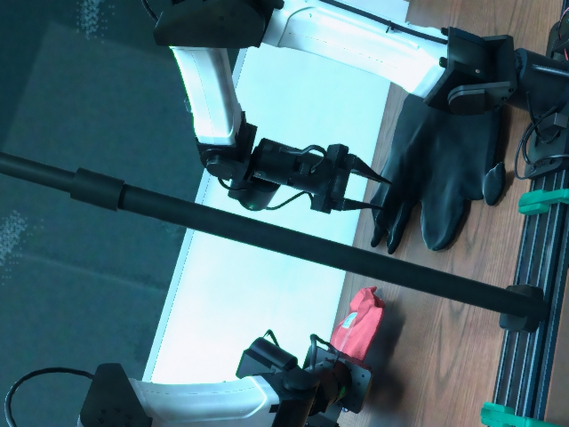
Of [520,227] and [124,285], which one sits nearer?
[520,227]

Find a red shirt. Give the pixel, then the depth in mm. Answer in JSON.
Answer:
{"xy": [356, 323], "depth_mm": 991}

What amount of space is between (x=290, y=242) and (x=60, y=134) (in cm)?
100.5

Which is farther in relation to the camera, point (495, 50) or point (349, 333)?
point (349, 333)

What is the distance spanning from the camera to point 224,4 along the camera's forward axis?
1.968 feet

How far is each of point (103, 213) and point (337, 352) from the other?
2.467 ft

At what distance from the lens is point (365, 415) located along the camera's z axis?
103.6 centimetres

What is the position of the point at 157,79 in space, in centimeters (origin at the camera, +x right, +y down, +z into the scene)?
(-30.8, -32.6, 146.1)

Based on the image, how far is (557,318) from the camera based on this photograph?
0.608 m

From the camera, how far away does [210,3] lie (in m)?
0.603

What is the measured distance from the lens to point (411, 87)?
67.3cm

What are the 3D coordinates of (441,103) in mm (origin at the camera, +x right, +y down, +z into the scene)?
(178, -125, 681)

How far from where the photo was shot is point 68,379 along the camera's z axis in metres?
1.316

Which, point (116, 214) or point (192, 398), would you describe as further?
point (116, 214)

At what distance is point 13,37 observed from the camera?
1407 millimetres

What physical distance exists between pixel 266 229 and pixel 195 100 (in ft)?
0.877

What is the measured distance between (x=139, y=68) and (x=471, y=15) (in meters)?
0.782

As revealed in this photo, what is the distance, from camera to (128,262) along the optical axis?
54.32 inches
